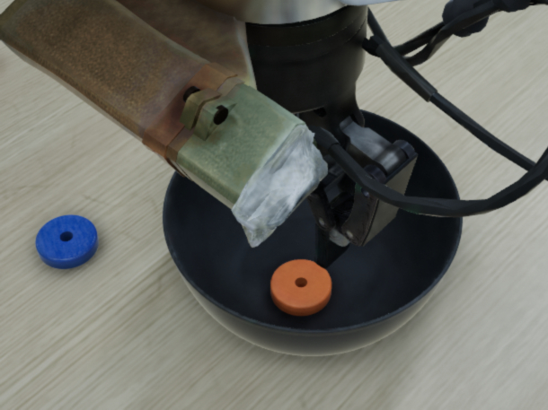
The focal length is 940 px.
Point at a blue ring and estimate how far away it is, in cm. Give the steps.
Position in the image: (54, 240)
Edge pixels: (37, 251), (96, 232)
Span in pixels = sqrt((96 - 37)^2 + (251 - 232)^2) = 62 px
Actual span ≈ 3.7 cm
Depth = focal length * actual span / span in pixels = 940 * 3.7 / 62 = 56.1 cm
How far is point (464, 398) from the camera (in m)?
0.534
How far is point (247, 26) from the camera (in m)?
0.364
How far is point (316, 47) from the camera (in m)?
0.375
